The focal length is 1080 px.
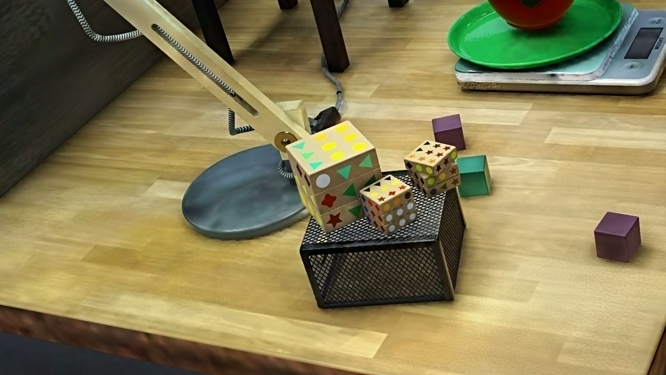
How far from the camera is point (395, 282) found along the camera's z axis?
82.7 centimetres

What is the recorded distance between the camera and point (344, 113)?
112.2cm

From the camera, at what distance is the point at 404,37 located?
124.1cm

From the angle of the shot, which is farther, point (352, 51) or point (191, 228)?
point (352, 51)

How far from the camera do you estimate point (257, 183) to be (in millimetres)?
1019

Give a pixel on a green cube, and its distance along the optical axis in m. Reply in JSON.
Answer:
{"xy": [470, 179], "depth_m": 0.930}

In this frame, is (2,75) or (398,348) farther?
(2,75)

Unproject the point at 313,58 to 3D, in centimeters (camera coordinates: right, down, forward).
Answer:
(-2.3, -15.0, 125.4)

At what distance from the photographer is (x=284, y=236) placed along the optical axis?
95.8 centimetres

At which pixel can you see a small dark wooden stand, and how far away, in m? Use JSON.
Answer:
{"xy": [331, 43], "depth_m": 1.184}

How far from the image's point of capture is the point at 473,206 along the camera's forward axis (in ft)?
3.040

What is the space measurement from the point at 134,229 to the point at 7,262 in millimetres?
127

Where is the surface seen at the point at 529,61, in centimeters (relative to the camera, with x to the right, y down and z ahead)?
(19.1, -12.3, 105.4)

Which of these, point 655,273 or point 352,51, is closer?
point 655,273

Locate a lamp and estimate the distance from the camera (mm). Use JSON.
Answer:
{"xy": [215, 197], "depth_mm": 1018}

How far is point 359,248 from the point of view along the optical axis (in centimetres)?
81.4

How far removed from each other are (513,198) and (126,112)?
0.523 metres

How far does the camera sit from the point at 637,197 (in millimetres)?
882

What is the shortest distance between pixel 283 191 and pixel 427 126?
164mm

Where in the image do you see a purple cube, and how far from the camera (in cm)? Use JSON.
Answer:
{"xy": [625, 236], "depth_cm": 80.3}

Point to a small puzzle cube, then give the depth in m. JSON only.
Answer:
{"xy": [382, 197], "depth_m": 0.805}

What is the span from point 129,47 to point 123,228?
343 millimetres
